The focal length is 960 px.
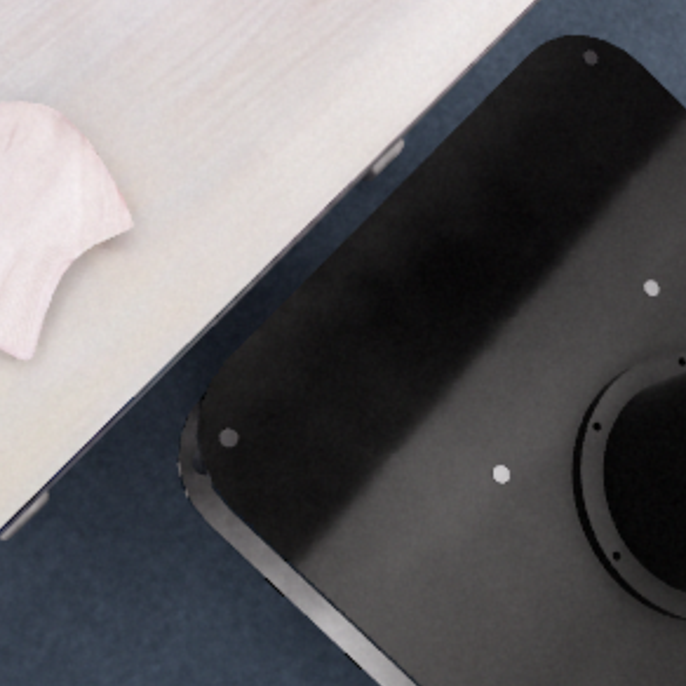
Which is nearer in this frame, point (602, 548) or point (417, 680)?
point (417, 680)

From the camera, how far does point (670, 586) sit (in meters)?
0.654

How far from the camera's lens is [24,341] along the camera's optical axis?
344 mm

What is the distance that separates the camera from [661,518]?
60.7 centimetres

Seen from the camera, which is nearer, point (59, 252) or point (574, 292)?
point (59, 252)

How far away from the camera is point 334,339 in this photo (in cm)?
64.6

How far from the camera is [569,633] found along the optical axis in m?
0.636

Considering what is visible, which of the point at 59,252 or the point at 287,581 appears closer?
the point at 59,252

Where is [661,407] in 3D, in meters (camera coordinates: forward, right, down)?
(0.625, 0.205, 0.042)

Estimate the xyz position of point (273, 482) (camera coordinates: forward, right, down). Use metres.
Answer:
(0.606, -0.044, 0.090)

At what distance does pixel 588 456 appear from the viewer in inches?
26.13

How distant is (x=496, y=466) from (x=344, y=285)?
16.2cm

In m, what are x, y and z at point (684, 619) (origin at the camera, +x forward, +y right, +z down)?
(0.656, 0.235, 0.190)

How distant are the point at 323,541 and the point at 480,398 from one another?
0.500 feet

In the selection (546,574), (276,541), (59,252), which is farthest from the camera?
(546,574)

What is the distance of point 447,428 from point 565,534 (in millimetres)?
110

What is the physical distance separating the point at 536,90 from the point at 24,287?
20.14 inches

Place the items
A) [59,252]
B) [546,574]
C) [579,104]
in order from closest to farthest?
[59,252], [546,574], [579,104]

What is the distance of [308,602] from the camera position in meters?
0.686

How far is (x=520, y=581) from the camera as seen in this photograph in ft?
2.087

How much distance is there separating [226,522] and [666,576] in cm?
30.6

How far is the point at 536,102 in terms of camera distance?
74.9cm

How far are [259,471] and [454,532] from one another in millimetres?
138
